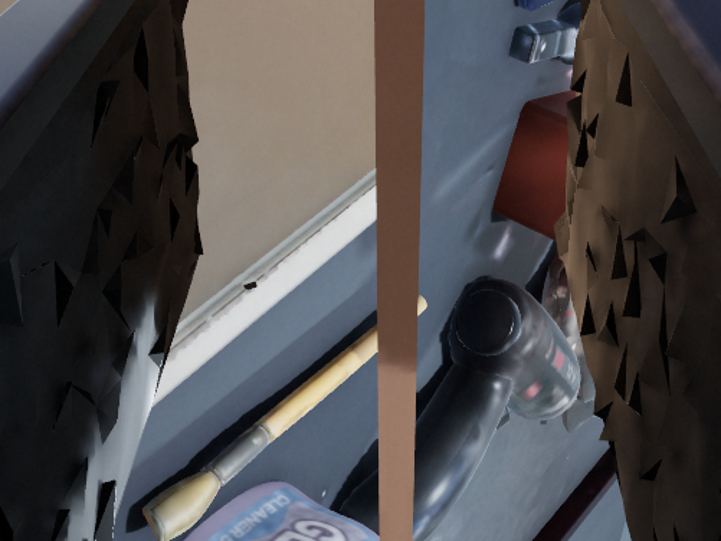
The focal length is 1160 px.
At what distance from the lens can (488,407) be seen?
0.651 metres

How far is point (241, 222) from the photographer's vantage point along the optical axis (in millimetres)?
432

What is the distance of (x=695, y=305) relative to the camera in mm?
51

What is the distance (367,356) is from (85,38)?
19.31 inches

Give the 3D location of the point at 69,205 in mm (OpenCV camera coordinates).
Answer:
(-14, -3, 57)

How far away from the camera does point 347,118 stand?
18.13 inches

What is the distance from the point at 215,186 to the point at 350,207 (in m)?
0.085

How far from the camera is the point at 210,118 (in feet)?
1.288

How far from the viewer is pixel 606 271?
73 mm

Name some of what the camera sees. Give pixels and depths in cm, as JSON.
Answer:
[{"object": "small thin paintbrush", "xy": [176, 518], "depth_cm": 47.2}]

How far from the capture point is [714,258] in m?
0.048

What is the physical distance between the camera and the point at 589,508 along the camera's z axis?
3.374 feet

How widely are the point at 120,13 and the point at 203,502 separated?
0.430 metres

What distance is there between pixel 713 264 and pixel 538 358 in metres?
0.620

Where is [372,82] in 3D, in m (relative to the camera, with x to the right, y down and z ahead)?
(0.005, -0.075, 0.464)
